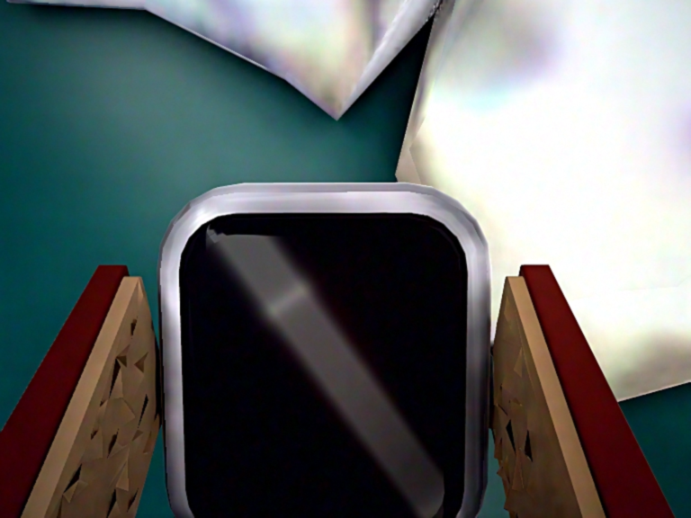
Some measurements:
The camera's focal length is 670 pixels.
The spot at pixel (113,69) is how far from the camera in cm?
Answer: around 14.0 cm
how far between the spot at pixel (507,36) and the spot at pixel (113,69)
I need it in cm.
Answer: around 8.0 cm
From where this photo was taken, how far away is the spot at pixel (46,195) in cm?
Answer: around 14.3 cm
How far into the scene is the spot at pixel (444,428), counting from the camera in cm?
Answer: around 8.6 cm
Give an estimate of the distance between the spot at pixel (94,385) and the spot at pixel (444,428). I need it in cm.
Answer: around 4.3 cm
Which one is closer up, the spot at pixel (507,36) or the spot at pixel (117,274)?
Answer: the spot at pixel (117,274)
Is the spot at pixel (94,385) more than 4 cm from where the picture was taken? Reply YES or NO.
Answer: YES
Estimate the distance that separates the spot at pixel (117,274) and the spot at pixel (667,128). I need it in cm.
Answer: around 9.4 cm
